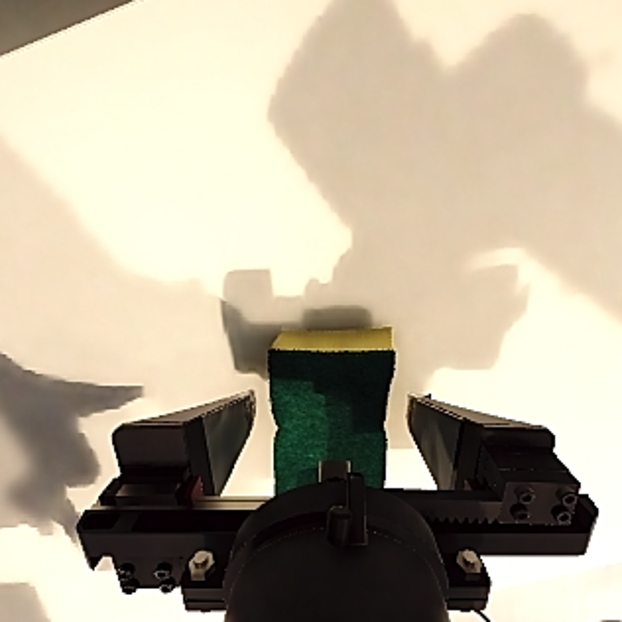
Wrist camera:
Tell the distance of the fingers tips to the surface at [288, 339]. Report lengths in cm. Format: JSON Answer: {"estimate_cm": 4.2}
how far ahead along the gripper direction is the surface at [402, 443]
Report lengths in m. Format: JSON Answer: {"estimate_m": 0.022}
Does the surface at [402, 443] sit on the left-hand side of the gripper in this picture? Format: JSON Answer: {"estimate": false}
